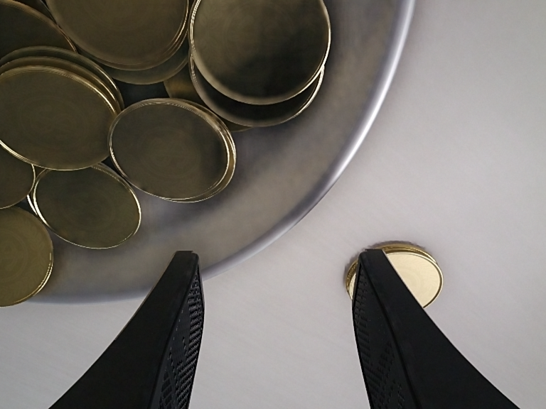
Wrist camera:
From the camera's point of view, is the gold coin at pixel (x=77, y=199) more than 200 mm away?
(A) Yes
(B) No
B
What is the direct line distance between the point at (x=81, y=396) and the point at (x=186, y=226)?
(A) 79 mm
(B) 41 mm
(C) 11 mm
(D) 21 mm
A
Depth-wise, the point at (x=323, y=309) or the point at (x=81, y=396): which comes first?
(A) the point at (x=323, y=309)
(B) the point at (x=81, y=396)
B
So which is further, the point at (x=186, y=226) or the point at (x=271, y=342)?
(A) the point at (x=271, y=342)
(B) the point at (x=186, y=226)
A
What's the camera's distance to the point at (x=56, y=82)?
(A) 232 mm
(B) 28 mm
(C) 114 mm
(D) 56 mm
C
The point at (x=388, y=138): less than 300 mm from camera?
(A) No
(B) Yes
B
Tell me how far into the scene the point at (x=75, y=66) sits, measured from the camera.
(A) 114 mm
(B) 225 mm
A
